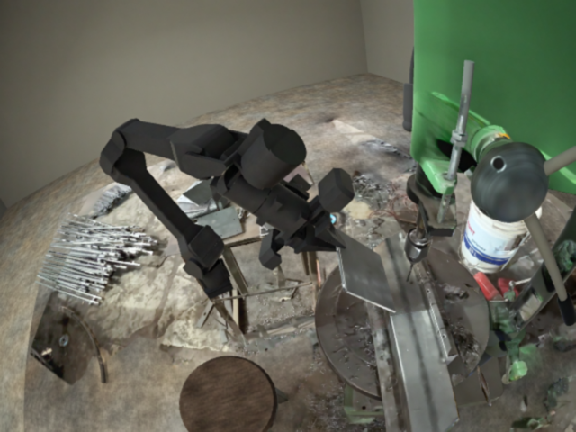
range to the press lever seen at [510, 177] (millimeters): 180
sensor-to-square grey metal plate seen at [355, 263] distance (millimeters): 436
camera range to the drill spindle seen at [427, 198] (millimeters): 329
3D distance between the drill spindle seen at [427, 198] and the press lever seen at [510, 177] (millimeters): 149
point-to-point distance the square grey metal plate seen at [355, 263]–the surface at [231, 391] (millimeters): 492
depth of the surface at [184, 227] (millimeters): 533
the surface at [214, 239] vs the surface at [214, 133] depth delta (millimeters): 201
nearest to cam (the surface at [430, 204]|the surface at [514, 153]): surface at [514, 153]
